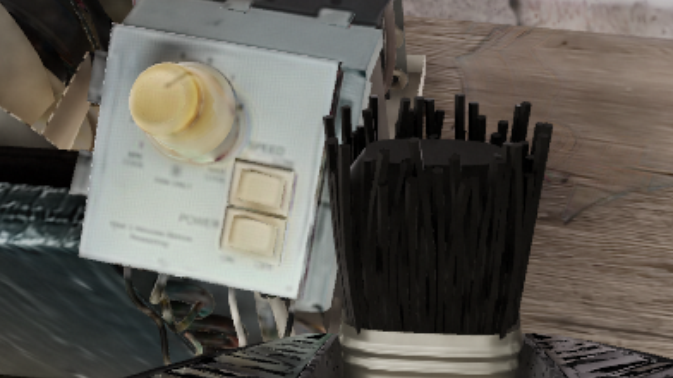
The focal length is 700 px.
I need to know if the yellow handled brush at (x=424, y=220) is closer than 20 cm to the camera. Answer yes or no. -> yes
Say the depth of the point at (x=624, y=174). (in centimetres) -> It's about 54.0 cm away.
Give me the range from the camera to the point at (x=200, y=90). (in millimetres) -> Its depth is about 237 mm.
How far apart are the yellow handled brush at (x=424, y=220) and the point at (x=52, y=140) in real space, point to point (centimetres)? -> About 33.8 cm apart.
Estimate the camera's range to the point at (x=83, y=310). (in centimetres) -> Its depth is about 34.0 cm.
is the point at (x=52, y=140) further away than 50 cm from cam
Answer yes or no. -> no
